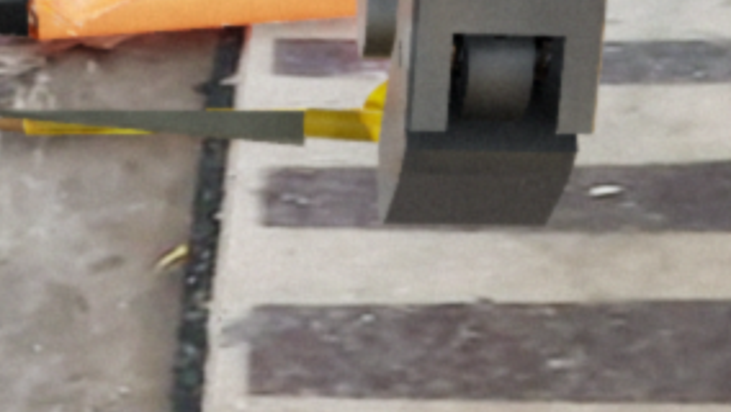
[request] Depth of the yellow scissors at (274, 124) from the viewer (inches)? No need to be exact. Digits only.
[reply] 27
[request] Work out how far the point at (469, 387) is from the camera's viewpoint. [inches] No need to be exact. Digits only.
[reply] 28
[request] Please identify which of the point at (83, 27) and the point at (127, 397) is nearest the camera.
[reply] point at (127, 397)
